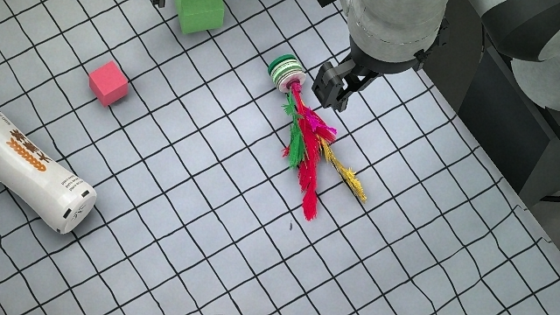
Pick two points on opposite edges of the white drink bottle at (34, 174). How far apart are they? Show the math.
Physical size ≈ 5.6 cm
Opposite edges: (18, 194), (48, 157)
Size in pixels = √((48 - 18)² + (194 - 157)²) = 48 px
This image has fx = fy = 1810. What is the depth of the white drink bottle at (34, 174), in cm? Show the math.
Distance = focal length × physical size / size in pixels = 1810 × 5.6 / 48 = 211.2 cm
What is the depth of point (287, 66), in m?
2.154
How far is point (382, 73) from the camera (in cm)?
174.8
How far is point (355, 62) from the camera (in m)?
1.763
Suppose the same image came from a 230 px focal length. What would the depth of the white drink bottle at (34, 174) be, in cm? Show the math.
Distance = focal length × physical size / size in pixels = 230 × 5.6 / 48 = 26.8 cm
